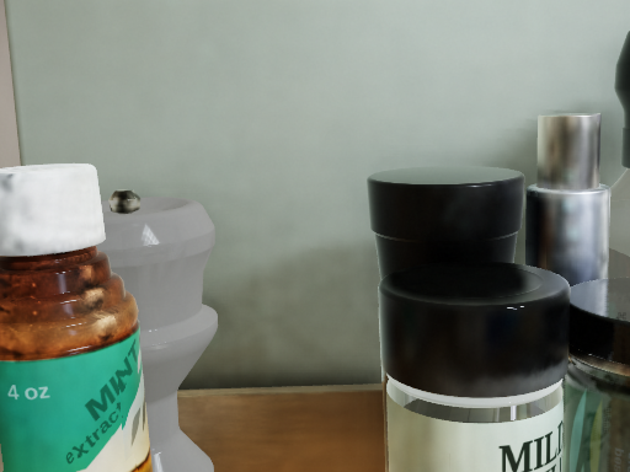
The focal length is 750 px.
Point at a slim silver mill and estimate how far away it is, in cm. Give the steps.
Location: (569, 221)
Edges: (525, 200), (610, 200)
Apparent size = 610 - 525 = 85 px
Physical size ≈ 2.5 cm
Depth = focal length · physical size / apparent size = 750 · 2.5 / 85 = 22.1 cm
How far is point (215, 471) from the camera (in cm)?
30.8
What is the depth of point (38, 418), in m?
0.182
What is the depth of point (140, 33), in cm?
29.5
